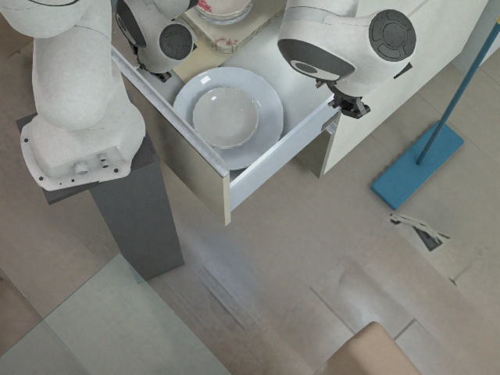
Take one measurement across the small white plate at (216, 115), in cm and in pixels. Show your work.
True size ≈ 15.1 cm
Opposite edges: (203, 94), (248, 139)
Size in pixels = √((248 - 203)² + (139 - 94)²) = 64 px
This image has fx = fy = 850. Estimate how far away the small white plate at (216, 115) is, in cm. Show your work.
Depth = focal length × true size / size in pixels = 850 × 15.1 / 64 = 200.5 cm
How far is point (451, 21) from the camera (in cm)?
209.5
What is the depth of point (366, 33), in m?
1.098
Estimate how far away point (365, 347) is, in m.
1.358
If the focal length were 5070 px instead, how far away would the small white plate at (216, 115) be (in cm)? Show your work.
Depth = focal length × true size / size in pixels = 5070 × 15.1 / 64 = 1196.2 cm
